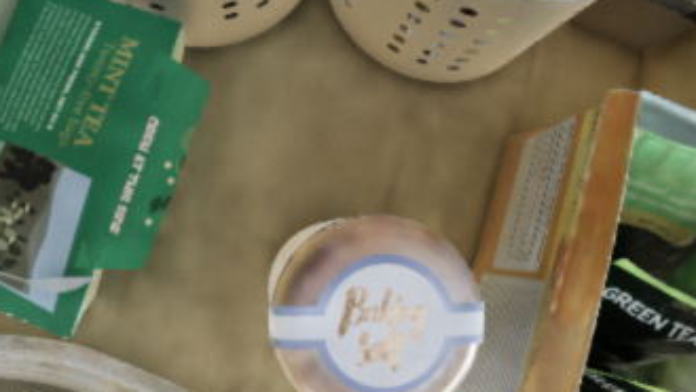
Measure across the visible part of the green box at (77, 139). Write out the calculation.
Real span ≈ 12.7 cm
Opposite edges: (14, 315), (126, 5)
Span in pixels = √((126 − 14)² + (315 − 5)²) = 330 px
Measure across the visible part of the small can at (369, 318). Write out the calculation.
Real span ≈ 4.1 cm
Opposite edges: (338, 381), (400, 256)
Span in pixels = √((400 − 338)² + (381 − 256)²) = 140 px
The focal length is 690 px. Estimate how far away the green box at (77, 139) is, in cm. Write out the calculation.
Distance = focal length × real span ÷ span in pixels = 690 × 12.7 ÷ 330 = 26.6 cm
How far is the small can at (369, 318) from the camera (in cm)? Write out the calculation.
Distance = focal length × real span ÷ span in pixels = 690 × 4.1 ÷ 140 = 20.2 cm
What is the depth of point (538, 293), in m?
0.24
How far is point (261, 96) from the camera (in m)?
0.34
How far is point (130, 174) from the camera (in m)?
0.25
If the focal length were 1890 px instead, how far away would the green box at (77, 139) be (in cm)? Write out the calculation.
Distance = focal length × real span ÷ span in pixels = 1890 × 12.7 ÷ 330 = 72.7 cm
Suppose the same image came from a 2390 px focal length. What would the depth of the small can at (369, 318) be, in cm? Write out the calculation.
Distance = focal length × real span ÷ span in pixels = 2390 × 4.1 ÷ 140 = 70.0 cm
